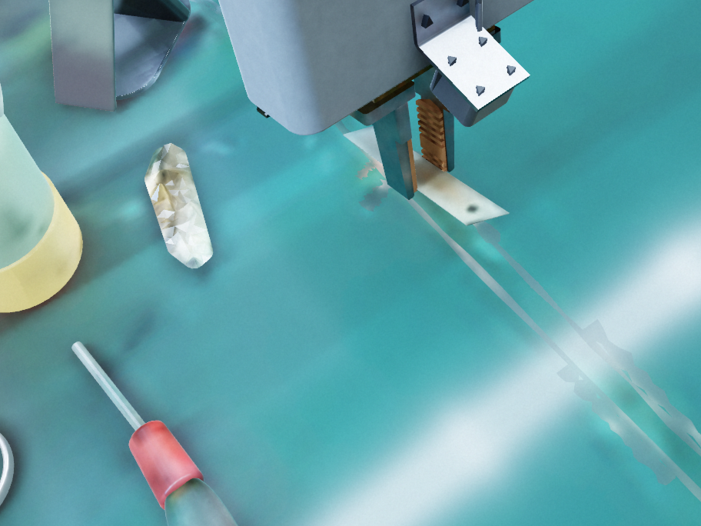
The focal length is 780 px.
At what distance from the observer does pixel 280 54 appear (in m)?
0.262

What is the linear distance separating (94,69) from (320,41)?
0.833 ft

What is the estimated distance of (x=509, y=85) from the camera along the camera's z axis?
29.0 cm

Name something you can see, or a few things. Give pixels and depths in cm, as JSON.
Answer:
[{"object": "phone stand", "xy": [88, 60], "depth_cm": 46.6}, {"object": "flat strip", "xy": [434, 188], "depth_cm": 37.0}, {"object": "green bottle", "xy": [12, 239], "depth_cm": 36.9}]

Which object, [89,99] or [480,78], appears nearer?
[480,78]

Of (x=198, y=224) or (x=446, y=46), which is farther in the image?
(x=198, y=224)

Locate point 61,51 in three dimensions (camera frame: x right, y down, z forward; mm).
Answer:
(-175, -128, 467)

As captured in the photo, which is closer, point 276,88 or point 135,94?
point 276,88

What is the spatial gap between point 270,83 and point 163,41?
264 mm

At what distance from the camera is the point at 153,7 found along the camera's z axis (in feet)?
1.611

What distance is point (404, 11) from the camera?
28.1 cm

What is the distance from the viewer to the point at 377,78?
0.291 m

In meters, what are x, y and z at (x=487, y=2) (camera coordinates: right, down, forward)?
(0.054, -0.103, 0.306)

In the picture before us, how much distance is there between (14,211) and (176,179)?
0.353 ft

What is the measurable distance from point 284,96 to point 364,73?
3.2 centimetres

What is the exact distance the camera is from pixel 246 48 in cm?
27.9

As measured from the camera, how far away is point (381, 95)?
1.005 ft

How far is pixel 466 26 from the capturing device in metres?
0.298
